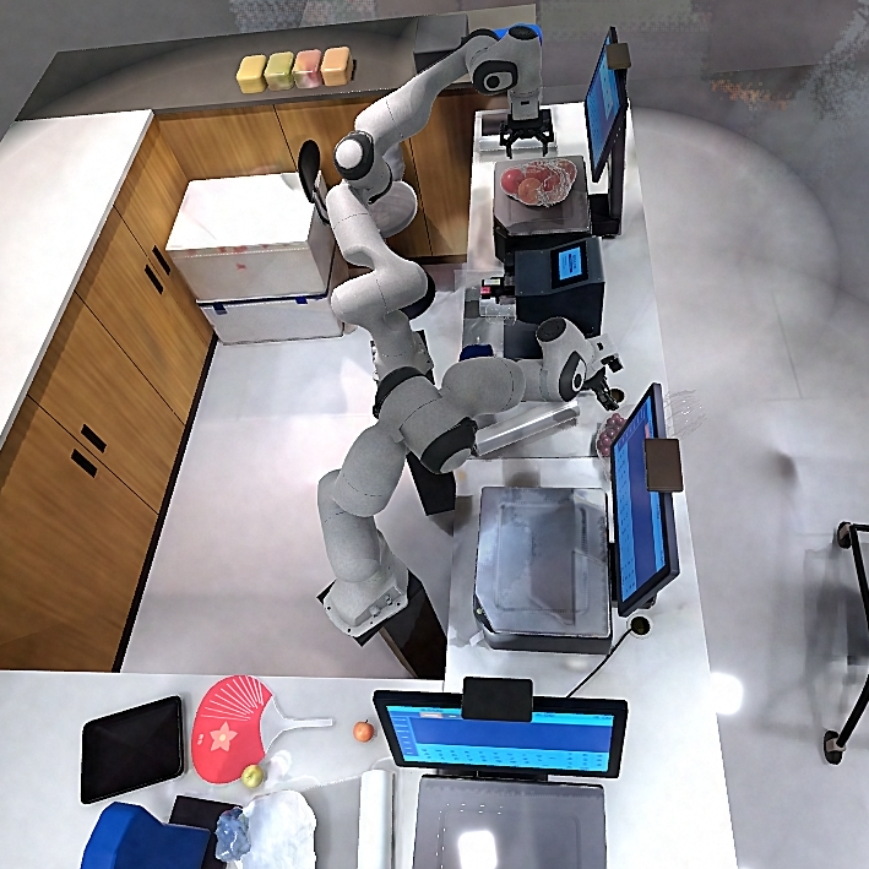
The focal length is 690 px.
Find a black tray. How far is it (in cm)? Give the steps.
Pixel: (155, 755)
Endpoints: (80, 765), (183, 734)
Size in the image = √((183 − 80)² + (765 − 734)²) = 108 px
True size ≈ 23.9 cm
Distance from the camera = focal length × true size ÷ size in the image = 690 × 23.9 ÷ 108 = 152.7 cm
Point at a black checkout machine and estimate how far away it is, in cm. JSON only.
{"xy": [656, 471], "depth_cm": 117.9}
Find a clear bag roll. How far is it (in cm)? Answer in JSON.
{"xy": [512, 435], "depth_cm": 187.5}
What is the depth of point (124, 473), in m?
2.588
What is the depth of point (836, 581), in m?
2.411
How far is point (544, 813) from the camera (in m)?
1.307
